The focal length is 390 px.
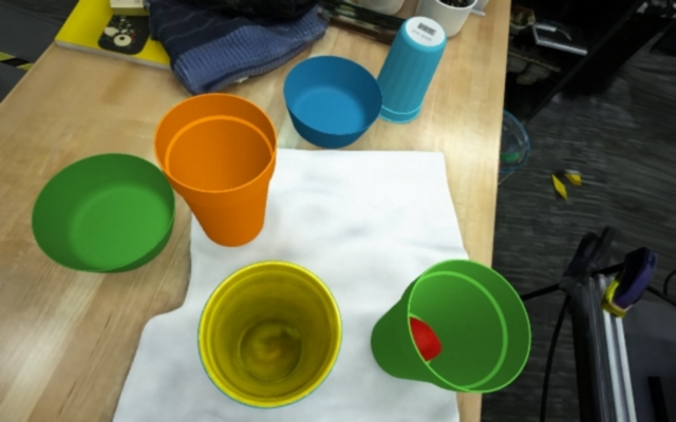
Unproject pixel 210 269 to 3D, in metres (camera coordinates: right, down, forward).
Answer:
(-0.127, 0.059, 0.386)

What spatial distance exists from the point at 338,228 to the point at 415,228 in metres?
0.091

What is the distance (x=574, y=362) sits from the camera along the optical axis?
1486 millimetres

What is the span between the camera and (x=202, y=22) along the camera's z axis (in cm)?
49.7

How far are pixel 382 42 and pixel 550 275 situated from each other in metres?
1.452

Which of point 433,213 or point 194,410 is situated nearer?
point 194,410

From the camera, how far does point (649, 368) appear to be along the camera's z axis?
486mm

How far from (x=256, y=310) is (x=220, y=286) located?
10.4 centimetres

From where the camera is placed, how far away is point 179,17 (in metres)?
0.487

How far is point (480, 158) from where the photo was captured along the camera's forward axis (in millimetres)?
514

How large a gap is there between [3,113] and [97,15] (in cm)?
17.0

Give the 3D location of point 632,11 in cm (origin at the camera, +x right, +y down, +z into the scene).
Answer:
(94.5, -64.3, 123.7)

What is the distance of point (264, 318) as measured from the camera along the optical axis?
37.2 centimetres

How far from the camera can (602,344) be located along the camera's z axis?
47.0 cm

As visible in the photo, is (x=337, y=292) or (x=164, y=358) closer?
(x=164, y=358)

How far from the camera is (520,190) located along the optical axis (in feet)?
5.913

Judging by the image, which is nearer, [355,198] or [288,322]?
[288,322]
